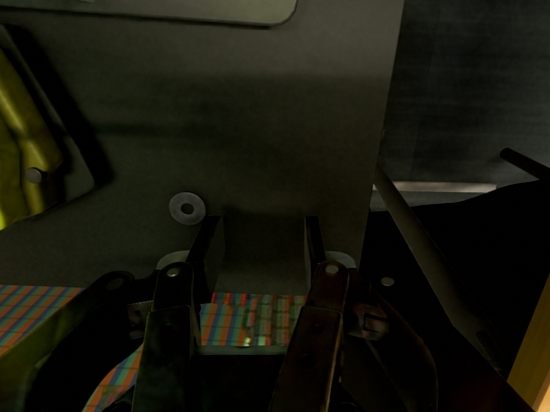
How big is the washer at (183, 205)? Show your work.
Actual span ~ 1.9 cm
Opposite edges: (171, 199), (204, 216)
Span in pixels = sqrt((204 - 171)**2 + (216 - 199)**2) = 37 px
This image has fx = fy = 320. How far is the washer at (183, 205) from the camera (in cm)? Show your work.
Distance from the camera = focal length * actual span / span in pixels = 320 * 1.9 / 37 = 16.4 cm
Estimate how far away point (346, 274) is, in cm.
11.4
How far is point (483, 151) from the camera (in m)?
1.040
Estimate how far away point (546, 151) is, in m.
1.037
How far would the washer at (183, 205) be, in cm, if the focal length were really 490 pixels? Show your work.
Distance from the camera = focal length * actual span / span in pixels = 490 * 1.9 / 37 = 25.2 cm
